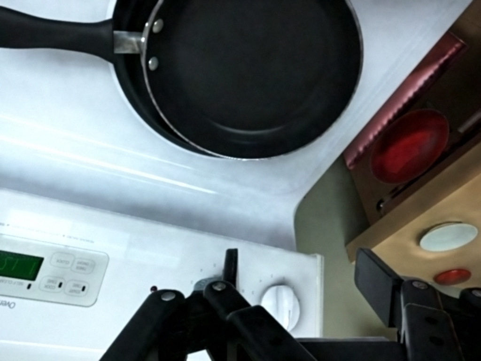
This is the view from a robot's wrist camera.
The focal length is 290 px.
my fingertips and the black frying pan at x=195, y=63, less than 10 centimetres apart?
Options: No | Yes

No

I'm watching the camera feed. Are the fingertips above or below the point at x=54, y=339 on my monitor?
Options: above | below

above

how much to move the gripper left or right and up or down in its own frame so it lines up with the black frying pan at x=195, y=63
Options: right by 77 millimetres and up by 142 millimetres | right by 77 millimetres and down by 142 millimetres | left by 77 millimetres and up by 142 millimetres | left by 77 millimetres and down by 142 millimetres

left by 77 millimetres and up by 142 millimetres

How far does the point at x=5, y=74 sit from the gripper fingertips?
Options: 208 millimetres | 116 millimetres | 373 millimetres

373 millimetres

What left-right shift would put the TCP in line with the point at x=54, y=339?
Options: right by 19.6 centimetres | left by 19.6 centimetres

left by 19.6 centimetres

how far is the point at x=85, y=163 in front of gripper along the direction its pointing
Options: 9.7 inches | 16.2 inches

9.7 inches

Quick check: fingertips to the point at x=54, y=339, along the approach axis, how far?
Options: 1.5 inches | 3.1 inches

3.1 inches

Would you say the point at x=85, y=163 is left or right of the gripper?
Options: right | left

left

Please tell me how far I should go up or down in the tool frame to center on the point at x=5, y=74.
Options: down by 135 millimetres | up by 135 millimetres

up by 135 millimetres

